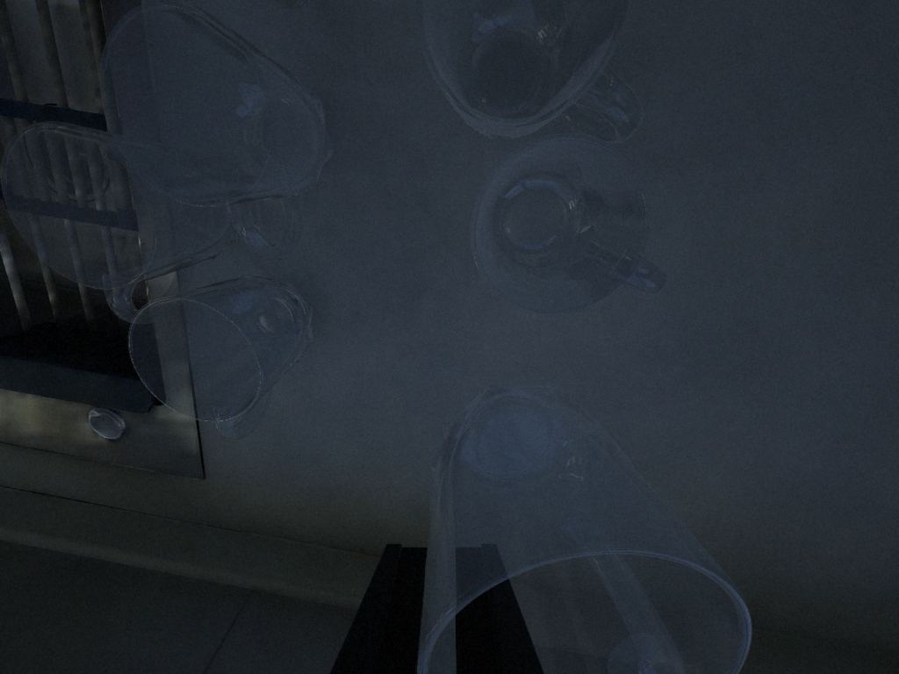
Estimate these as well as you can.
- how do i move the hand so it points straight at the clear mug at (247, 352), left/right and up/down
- left: 14.4 cm and up: 5.7 cm
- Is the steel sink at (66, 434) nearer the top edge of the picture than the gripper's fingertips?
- yes
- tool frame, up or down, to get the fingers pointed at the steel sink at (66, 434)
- down
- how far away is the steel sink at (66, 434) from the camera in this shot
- 34.4 cm
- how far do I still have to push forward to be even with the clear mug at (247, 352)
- 16.5 cm
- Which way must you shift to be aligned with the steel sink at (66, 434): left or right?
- left
